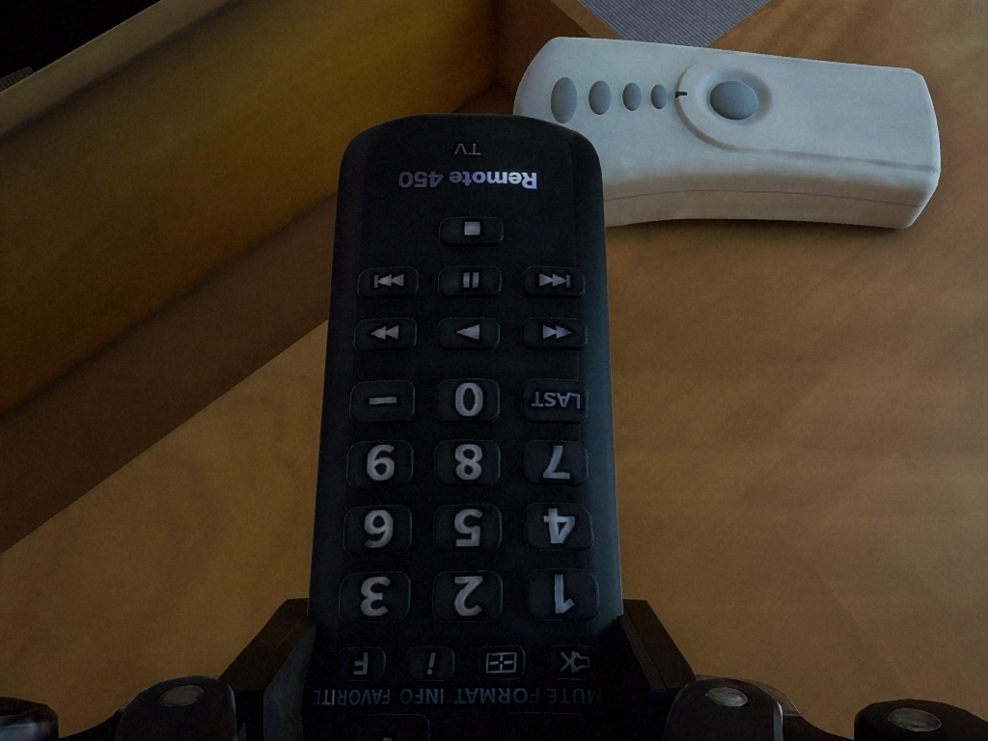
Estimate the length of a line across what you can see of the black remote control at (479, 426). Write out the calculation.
Actual span ~ 5.0 cm
Edges: (320, 426), (613, 426)
Span in pixels = 613 - 320 = 293 px
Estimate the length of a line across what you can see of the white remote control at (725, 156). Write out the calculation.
Actual span ~ 5.1 cm
Edges: (722, 218), (731, 51)
Span in pixels = sqrt((731 - 722)**2 + (218 - 51)**2) = 167 px
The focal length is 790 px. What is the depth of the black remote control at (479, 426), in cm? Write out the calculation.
Depth = focal length * actual span / span in pixels = 790 * 5.0 / 293 = 13.5 cm
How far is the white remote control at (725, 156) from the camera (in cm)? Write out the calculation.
Depth = focal length * actual span / span in pixels = 790 * 5.1 / 167 = 24.1 cm
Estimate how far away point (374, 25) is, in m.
0.434
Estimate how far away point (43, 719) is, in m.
0.086
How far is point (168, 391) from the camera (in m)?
0.475
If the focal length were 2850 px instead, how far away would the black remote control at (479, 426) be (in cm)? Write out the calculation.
Depth = focal length * actual span / span in pixels = 2850 * 5.0 / 293 = 48.6 cm
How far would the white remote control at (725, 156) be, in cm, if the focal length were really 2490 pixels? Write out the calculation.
Depth = focal length * actual span / span in pixels = 2490 * 5.1 / 167 = 76.0 cm
